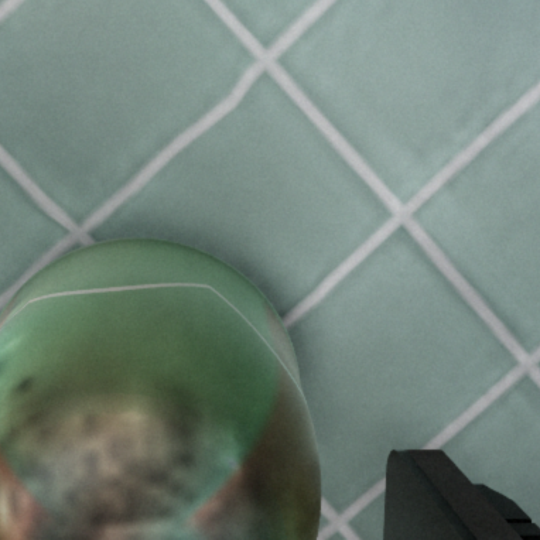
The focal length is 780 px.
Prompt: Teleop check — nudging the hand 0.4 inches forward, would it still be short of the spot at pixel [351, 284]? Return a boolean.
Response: true

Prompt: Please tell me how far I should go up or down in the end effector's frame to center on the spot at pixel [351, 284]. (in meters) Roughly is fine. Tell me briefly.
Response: It's 0.03 meters up.

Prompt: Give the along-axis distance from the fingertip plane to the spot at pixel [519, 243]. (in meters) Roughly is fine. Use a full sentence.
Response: The fingertips would draw level with the spot at pixel [519, 243] after a forward move of 0.03 meters.

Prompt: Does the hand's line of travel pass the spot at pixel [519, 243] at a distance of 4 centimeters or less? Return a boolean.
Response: false

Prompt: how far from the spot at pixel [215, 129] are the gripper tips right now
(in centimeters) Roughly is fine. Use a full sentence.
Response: Measured at the fingertips, my distance to the spot at pixel [215, 129] is 6 centimeters.

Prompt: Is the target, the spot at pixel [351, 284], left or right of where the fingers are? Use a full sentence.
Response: Horizontally, the spot at pixel [351, 284] is offset from the gripper to the right.

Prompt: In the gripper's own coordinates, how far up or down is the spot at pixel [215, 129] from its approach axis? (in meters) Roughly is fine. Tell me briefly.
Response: You'd move 0.06 meters up.

